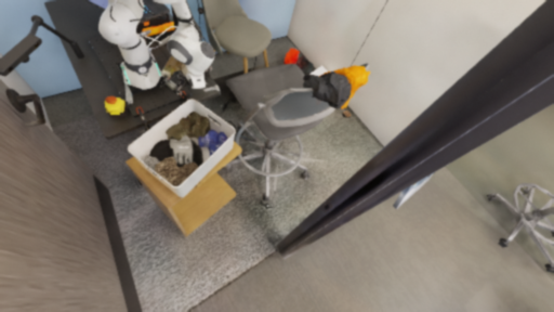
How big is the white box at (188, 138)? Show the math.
Real span ≈ 39.8 cm
Opposite edges: (152, 175), (214, 113)
Apparent span = √((214 - 152)² + (175 - 113)²) = 88 px
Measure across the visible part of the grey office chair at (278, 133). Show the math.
Real span ≈ 74.7 cm
Opposite edges: (277, 176), (281, 65)
Apparent span = √((281 - 277)² + (176 - 65)²) = 111 px
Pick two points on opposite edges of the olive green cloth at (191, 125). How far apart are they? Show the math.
Real span ≈ 19.4 cm
Opposite edges: (168, 128), (209, 123)
Apparent span = √((209 - 168)² + (128 - 123)²) = 41 px
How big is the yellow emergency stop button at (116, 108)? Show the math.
Real span ≈ 10.1 cm
Opposite edges: (116, 97), (116, 118)
Apparent span = 118 - 97 = 21 px
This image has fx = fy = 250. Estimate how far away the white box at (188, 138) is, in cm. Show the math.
Distance from the camera = focal length × real span / apparent span = 250 × 39.8 / 88 = 113.1 cm
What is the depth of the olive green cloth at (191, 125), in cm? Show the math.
Distance from the camera = focal length × real span / apparent span = 250 × 19.4 / 41 = 118.3 cm
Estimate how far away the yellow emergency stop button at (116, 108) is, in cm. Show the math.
Distance from the camera = focal length × real span / apparent span = 250 × 10.1 / 21 = 120.2 cm
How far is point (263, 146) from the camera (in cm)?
190.5
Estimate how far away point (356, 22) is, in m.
2.143
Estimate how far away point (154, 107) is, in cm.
127.2
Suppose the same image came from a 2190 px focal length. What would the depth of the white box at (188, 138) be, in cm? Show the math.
Distance from the camera = focal length × real span / apparent span = 2190 × 39.8 / 88 = 990.5 cm
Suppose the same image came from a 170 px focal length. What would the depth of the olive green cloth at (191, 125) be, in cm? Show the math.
Distance from the camera = focal length × real span / apparent span = 170 × 19.4 / 41 = 80.4 cm
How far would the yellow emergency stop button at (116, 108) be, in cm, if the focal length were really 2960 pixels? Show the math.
Distance from the camera = focal length × real span / apparent span = 2960 × 10.1 / 21 = 1423.6 cm
